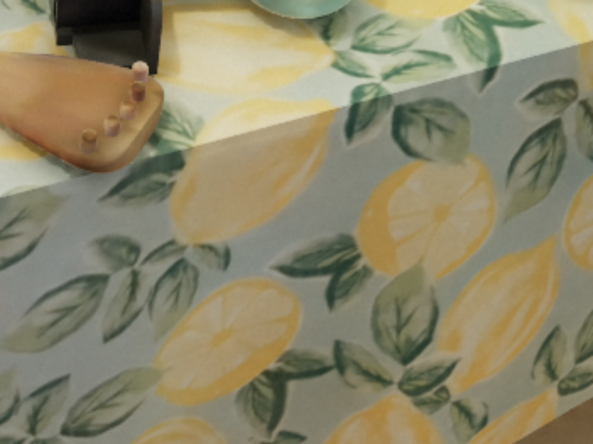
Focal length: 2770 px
The camera sees the wooden utensil seen at <17, 92> at a depth of 124 centimeters.
The spot at <108, 424> sits 134 centimeters from the camera.
The picture puts the spot at <382, 39> at a depth of 131 centimeters.
From where the picture was taken, the spot at <173, 49> is about 129 centimeters away.
Of the spot at <402, 441> and the spot at <59, 257>, the shallower in depth is the spot at <59, 257>.
